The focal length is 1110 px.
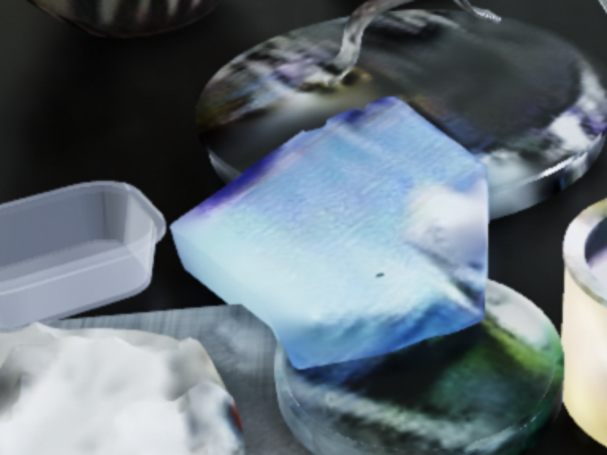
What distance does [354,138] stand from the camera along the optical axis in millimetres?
529

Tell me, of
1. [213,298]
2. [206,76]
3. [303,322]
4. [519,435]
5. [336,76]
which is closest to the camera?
[519,435]

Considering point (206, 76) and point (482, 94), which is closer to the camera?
point (482, 94)

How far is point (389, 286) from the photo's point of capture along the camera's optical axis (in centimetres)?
43.7

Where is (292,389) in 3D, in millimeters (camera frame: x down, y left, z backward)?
(58, 4, -399)

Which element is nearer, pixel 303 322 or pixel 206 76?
pixel 303 322

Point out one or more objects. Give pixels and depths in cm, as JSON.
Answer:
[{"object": "clear tub", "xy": [48, 282], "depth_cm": 44.9}, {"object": "pot lid", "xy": [495, 105], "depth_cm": 54.8}, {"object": "blue cloth", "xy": [431, 191], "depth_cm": 48.5}, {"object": "dark green lid", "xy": [461, 390], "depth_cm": 39.0}]

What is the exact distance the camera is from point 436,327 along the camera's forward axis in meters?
0.41

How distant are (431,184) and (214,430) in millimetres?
168

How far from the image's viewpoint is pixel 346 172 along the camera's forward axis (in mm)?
506

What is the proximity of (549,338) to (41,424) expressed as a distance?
183 mm

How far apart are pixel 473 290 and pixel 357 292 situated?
4.4cm

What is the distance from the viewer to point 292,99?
57.4 cm

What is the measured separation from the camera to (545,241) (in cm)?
49.4

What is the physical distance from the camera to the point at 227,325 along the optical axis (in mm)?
450

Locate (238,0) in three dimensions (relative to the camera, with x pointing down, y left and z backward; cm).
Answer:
(-15.7, 4.5, -76.8)

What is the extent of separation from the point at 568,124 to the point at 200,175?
18.4 centimetres

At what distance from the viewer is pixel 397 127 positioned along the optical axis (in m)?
0.53
